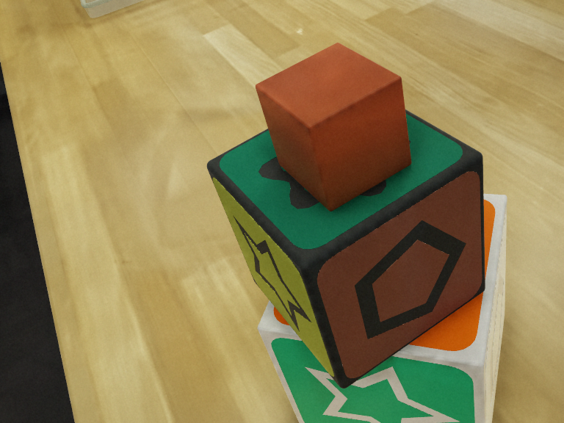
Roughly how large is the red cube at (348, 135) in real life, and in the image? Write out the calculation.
Actual size ~ 3.5 cm
Opposite edges: (307, 57), (374, 186)
Size in pixels = sqrt((374 - 307)**2 + (186 - 57)**2) = 145 px
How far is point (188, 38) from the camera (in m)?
0.53
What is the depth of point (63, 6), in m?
0.67
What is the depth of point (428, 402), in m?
0.19
